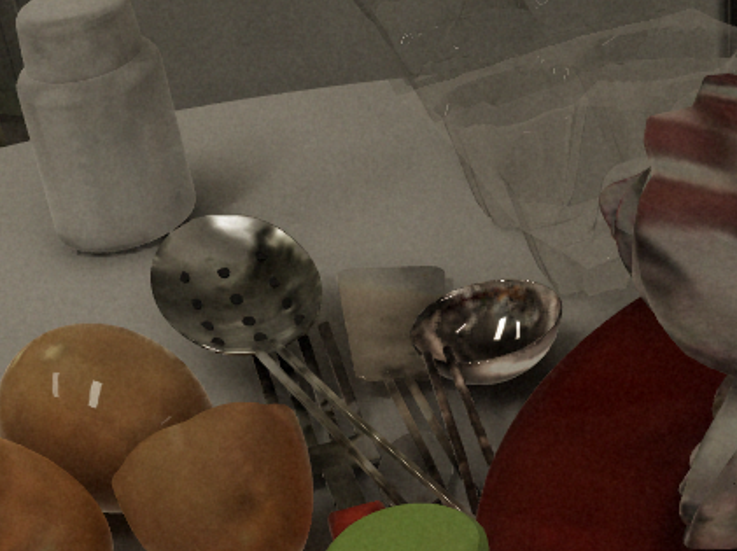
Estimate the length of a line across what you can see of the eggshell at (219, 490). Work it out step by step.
Actual size ~ 4.4 cm
Opposite edges: (113, 490), (312, 490)
Size in the image = 312 - 113 = 199 px
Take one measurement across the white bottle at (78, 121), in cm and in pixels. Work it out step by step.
Actual size ~ 4.4 cm
Opposite edges: (28, 134), (171, 98)
Size in the image = sqrt((171 - 28)**2 + (134 - 98)**2) = 147 px
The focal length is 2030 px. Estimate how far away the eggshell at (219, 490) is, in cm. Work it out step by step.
Distance from the camera = focal length * actual size / size in the image = 2030 * 4.4 / 199 = 44.9 cm
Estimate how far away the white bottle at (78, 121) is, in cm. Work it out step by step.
Distance from the camera = focal length * actual size / size in the image = 2030 * 4.4 / 147 = 60.8 cm
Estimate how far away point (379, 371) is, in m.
0.513
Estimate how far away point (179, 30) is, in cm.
124.8
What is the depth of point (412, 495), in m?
0.473
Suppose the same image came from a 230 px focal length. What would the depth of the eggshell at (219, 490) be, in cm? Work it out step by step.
Distance from the camera = focal length * actual size / size in the image = 230 * 4.4 / 199 = 5.1 cm
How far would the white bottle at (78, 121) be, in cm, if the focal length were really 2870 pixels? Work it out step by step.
Distance from the camera = focal length * actual size / size in the image = 2870 * 4.4 / 147 = 85.9 cm
